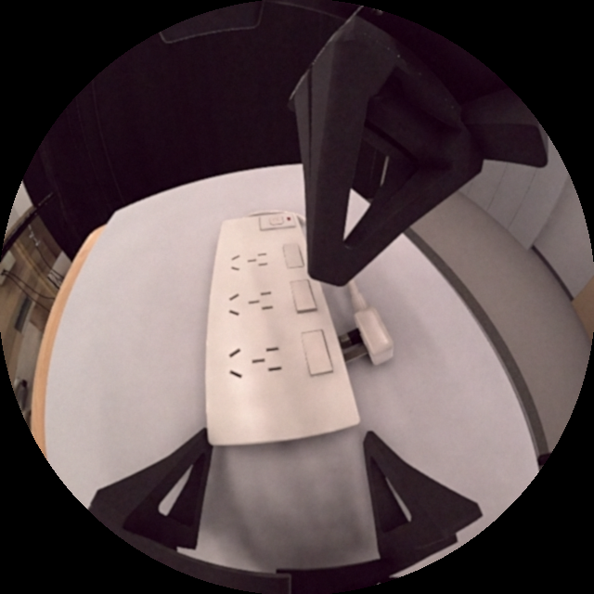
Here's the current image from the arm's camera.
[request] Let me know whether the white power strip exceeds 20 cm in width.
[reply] No
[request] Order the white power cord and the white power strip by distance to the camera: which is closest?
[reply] white power cord
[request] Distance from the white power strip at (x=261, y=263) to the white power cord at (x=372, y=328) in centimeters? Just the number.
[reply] 10.2
